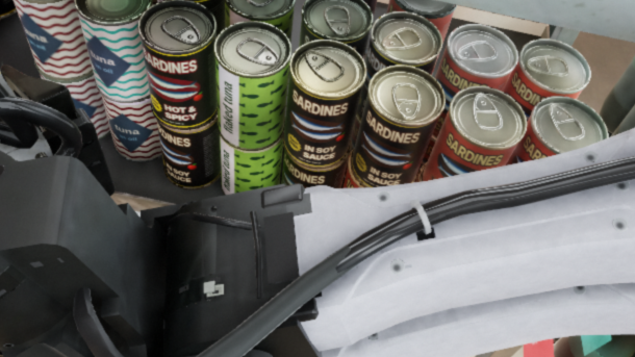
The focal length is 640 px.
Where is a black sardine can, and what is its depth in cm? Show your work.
Location: (409, 116)
Edge pixels: (361, 119), (431, 137)
Apparent size = √((431 − 361)² + (137 − 119)²) = 72 px
Real size ≈ 5.1 cm
Depth = focal length × real size / apparent size = 640 × 5.1 / 72 = 45.3 cm
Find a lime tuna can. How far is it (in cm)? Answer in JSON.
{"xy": [256, 87], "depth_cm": 44.1}
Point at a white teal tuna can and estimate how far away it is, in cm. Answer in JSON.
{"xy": [120, 68], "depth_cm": 48.3}
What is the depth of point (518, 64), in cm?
47.7
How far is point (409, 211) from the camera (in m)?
0.268
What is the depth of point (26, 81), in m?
0.370
